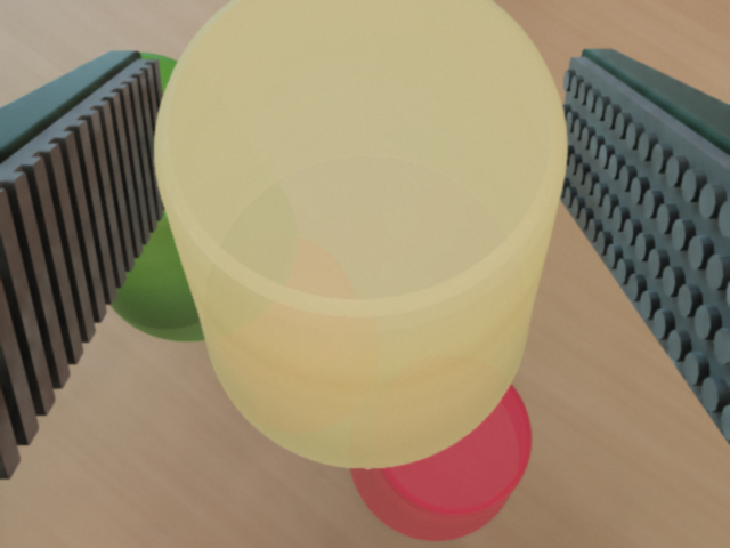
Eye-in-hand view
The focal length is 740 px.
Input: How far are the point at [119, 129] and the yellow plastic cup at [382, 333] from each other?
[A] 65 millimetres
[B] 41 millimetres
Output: B
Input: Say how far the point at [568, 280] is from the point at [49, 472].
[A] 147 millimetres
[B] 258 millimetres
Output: B
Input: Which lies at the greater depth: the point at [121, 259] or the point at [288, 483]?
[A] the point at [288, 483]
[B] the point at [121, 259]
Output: A
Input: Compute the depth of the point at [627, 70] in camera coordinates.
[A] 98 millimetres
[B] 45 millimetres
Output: A
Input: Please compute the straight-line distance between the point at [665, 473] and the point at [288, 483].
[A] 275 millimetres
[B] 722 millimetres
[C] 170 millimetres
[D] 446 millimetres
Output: C
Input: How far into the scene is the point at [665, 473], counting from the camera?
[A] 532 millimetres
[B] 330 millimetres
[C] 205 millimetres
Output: B
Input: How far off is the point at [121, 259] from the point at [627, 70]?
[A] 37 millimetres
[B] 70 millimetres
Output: B
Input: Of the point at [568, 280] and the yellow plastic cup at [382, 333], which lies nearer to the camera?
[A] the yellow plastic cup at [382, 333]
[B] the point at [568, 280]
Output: A
